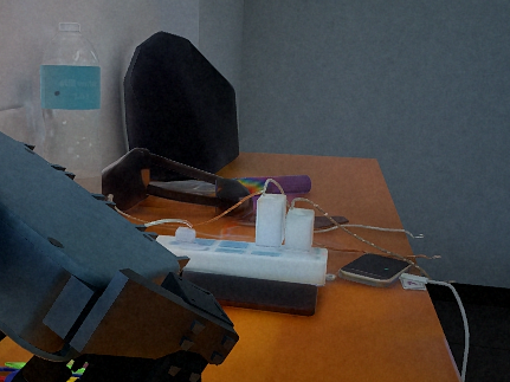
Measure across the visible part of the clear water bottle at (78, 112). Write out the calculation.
Actual span ≈ 9.1 cm
Edges: (41, 112), (100, 112)
Apparent span = 100 − 41 = 59 px
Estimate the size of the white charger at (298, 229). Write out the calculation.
Actual span ≈ 5.2 cm
Edges: (298, 250), (300, 208)
Apparent span = √((300 − 298)² + (250 − 208)²) = 42 px
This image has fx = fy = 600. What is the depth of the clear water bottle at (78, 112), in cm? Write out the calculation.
Depth = focal length × actual span ÷ apparent span = 600 × 9.1 ÷ 59 = 92.5 cm
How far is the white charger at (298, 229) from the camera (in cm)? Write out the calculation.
Depth = focal length × actual span ÷ apparent span = 600 × 5.2 ÷ 42 = 74.3 cm
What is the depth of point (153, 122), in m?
1.326
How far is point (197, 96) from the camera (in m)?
1.456
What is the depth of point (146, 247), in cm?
22.9
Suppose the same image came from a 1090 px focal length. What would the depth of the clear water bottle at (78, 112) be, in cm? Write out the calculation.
Depth = focal length × actual span ÷ apparent span = 1090 × 9.1 ÷ 59 = 168.1 cm
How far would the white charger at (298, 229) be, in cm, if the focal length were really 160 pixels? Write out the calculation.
Depth = focal length × actual span ÷ apparent span = 160 × 5.2 ÷ 42 = 19.8 cm
